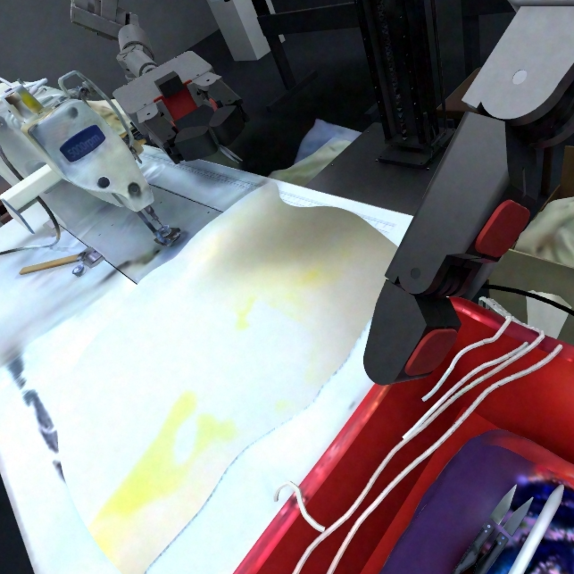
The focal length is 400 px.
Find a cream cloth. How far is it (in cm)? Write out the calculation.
Pixel: (168, 398)
Opposite edges: (73, 501), (350, 211)
Span in the image = √((350 − 73)² + (501 − 211)²) = 401 px
True span ≈ 44.9 cm
Depth = focal length × true span ÷ span in the image = 400 × 44.9 ÷ 401 = 44.8 cm
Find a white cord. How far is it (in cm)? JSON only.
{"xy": [361, 519], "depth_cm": 31.8}
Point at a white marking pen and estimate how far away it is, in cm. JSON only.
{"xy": [539, 527], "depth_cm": 33.2}
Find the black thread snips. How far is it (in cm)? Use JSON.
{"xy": [499, 547], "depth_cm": 33.1}
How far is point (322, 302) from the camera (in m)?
0.442
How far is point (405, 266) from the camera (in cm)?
20.6
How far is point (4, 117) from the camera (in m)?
0.564
